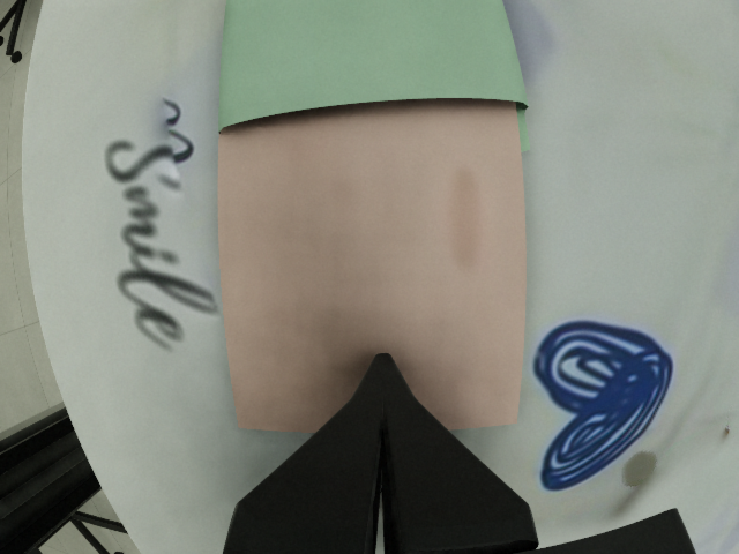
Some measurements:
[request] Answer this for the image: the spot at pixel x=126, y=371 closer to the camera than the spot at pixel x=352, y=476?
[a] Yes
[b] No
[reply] [b]
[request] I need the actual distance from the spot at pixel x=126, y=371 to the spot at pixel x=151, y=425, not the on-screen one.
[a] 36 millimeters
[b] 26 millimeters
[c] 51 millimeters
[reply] [b]
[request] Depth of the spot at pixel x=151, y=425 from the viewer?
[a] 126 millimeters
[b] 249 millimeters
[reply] [a]
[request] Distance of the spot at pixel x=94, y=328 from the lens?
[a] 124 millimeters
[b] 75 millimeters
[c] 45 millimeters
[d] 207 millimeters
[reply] [a]
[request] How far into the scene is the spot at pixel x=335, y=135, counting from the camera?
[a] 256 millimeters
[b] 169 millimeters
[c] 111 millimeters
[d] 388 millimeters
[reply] [c]
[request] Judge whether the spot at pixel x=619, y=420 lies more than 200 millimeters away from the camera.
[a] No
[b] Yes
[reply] [a]
